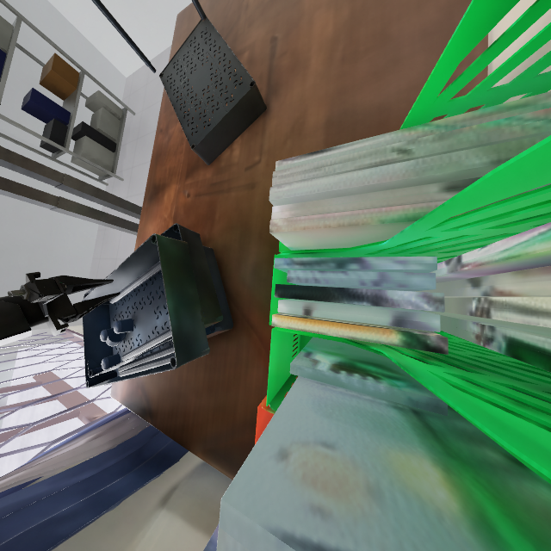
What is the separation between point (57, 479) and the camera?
1.072ft

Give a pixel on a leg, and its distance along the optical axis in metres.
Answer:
[126, 292], 0.431 metres

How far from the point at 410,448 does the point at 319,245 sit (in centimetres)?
17.2

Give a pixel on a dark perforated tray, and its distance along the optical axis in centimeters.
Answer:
[175,76], 54.0 centimeters

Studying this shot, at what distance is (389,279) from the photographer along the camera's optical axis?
0.167 metres

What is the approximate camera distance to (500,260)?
0.091m

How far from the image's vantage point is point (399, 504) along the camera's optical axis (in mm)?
67

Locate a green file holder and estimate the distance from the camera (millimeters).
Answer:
(481, 17), 87 millimeters

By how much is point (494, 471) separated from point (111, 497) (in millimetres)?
553

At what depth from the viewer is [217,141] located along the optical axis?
0.467 metres

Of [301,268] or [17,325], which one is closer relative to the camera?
[301,268]

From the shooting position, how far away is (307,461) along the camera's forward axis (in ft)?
0.265

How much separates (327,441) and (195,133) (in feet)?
2.141

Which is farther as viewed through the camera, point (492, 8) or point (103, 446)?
point (103, 446)

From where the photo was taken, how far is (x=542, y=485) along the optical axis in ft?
0.254

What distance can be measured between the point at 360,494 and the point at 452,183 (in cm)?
18.7

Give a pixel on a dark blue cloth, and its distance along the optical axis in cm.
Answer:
(131, 461), 39.5 cm

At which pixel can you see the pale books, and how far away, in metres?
(430,168), 0.122 metres

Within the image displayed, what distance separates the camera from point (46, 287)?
23.5 cm

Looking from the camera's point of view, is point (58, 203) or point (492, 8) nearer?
point (492, 8)

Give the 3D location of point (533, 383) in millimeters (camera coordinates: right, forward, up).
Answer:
(153, 102, -64)

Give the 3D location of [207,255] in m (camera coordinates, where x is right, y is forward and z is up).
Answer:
(-0.173, 0.434, 0.051)
